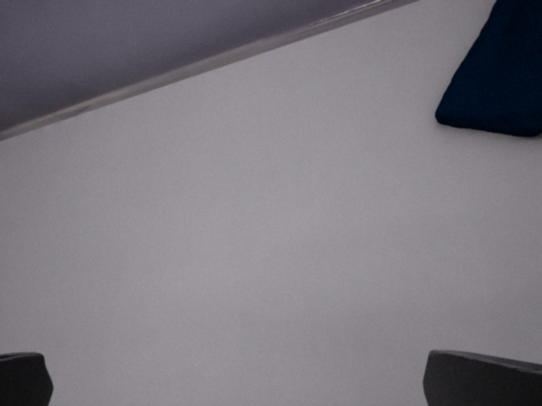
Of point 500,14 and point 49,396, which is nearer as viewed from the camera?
point 49,396

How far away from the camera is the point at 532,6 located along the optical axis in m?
0.387

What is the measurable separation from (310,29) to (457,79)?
244 mm

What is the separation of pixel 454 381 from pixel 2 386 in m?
0.088

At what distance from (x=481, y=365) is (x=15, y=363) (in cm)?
8.9

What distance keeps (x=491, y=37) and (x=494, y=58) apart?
0.067 ft

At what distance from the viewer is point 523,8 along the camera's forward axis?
390 millimetres

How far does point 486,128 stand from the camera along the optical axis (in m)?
0.377

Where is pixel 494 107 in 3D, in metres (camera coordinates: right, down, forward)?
(0.175, -0.074, 0.364)

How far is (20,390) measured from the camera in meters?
0.097

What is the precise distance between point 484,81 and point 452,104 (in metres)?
0.030

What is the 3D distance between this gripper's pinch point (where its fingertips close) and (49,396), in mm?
46

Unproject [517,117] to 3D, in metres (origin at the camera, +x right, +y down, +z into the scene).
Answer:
(0.186, -0.065, 0.352)

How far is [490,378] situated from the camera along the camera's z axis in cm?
7.8

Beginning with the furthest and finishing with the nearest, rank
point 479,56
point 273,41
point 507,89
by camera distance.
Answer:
1. point 273,41
2. point 479,56
3. point 507,89

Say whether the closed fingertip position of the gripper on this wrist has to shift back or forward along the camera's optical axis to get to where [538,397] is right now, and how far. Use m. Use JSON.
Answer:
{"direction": "back", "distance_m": 0.042}

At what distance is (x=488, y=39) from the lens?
38.9 centimetres

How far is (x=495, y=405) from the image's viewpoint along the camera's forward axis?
3.01 inches

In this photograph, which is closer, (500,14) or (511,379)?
(511,379)

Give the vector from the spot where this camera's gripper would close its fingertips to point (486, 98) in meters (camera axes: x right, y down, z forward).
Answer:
(0.179, -0.114, 0.264)

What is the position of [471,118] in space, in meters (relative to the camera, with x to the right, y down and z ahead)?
(0.162, -0.068, 0.377)

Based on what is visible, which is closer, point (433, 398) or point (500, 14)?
point (433, 398)

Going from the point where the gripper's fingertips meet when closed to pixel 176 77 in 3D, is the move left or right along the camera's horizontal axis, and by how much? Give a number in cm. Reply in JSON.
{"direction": "left", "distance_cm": 12.7}

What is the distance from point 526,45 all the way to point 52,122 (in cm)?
69.7

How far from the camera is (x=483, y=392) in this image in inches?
3.18

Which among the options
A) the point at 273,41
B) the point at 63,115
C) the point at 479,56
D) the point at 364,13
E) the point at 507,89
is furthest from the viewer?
the point at 63,115

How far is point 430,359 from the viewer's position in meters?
0.105
